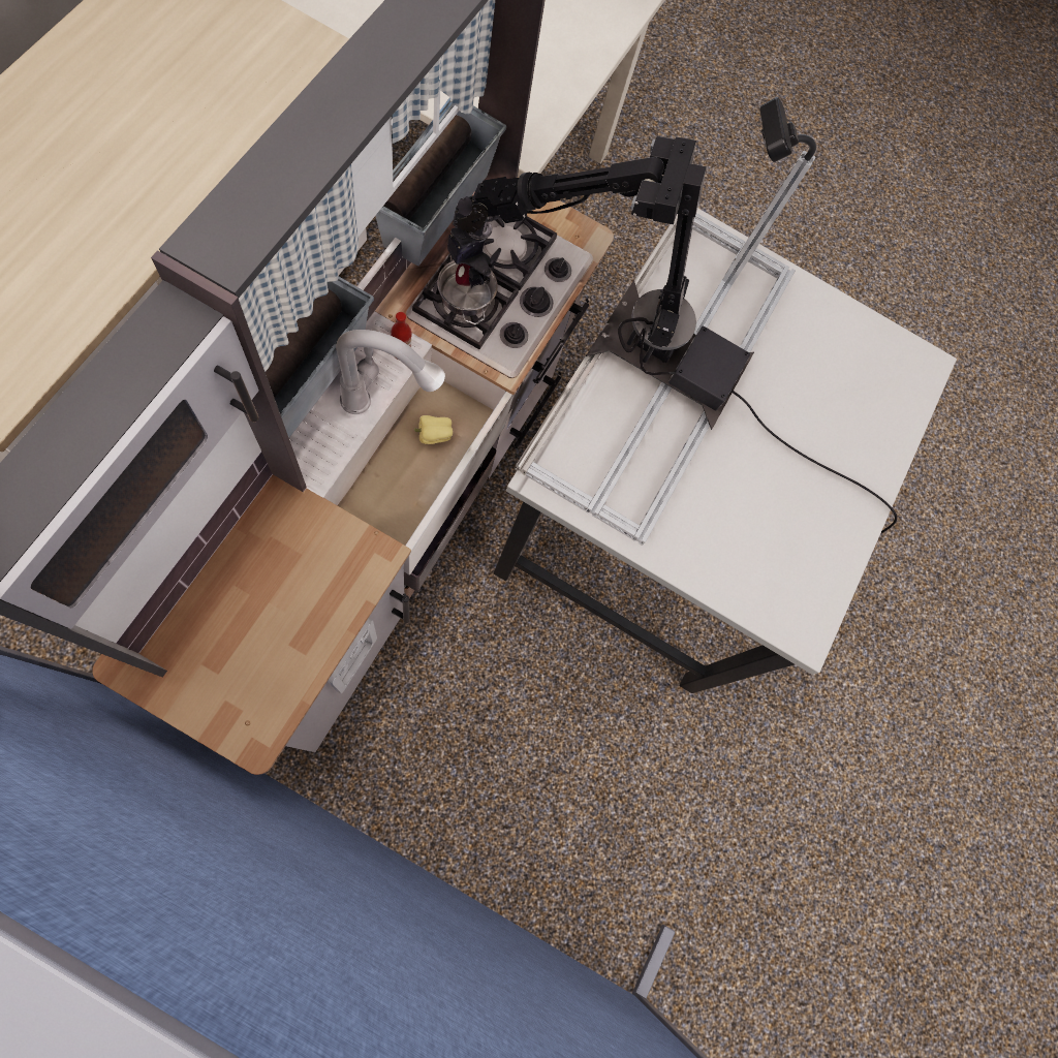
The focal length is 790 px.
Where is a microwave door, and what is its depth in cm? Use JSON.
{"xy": [81, 529], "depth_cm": 73.2}
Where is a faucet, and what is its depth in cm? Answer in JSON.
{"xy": [419, 367], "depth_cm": 111.7}
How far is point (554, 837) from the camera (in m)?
1.643
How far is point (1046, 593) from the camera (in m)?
1.974
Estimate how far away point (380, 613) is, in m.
1.388
